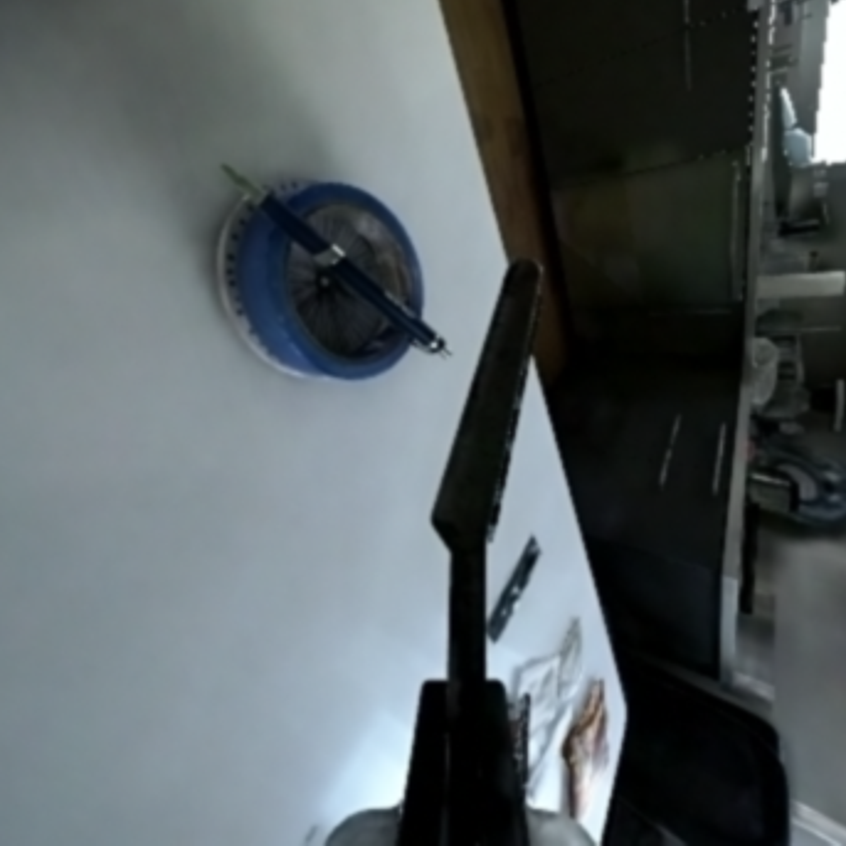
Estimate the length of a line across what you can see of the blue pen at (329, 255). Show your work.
Real size ≈ 14.0 cm
Edge pixels: (223, 163), (446, 357)
Size in pixels = √((446 − 223)² + (357 − 163)²) = 296 px
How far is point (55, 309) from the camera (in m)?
0.141
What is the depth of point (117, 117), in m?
0.152
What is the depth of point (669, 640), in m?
1.403
